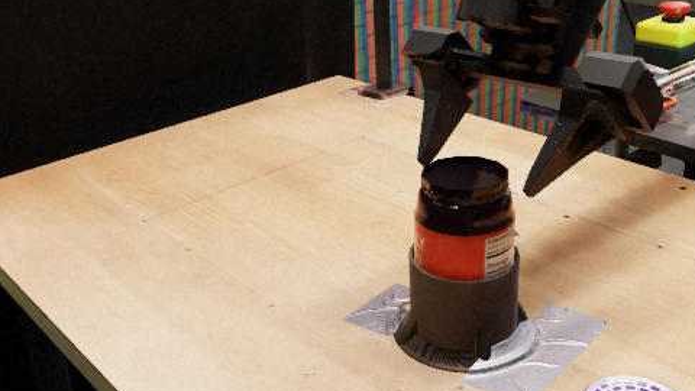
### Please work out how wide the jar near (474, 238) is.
6.9 cm

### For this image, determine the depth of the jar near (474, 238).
57.2 cm

